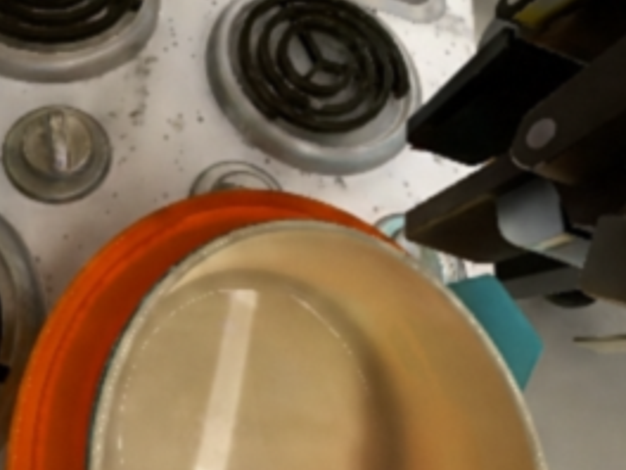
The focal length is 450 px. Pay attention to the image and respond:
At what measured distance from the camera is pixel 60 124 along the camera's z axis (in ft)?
0.576

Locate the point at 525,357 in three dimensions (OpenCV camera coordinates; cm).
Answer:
(5.3, 3.3, 17.2)

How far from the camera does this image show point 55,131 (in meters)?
0.174

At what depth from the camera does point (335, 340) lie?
0.679ft

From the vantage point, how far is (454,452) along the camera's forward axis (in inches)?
7.27

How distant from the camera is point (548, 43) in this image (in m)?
0.105

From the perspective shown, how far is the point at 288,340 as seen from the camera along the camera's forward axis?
0.196 m

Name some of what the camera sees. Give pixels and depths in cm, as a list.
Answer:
- cream container (337, 459): 19.5 cm

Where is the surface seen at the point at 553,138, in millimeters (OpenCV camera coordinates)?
(31, -16, 82)

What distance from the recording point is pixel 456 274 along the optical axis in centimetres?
26.5

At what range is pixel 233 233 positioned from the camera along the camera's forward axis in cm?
13.3
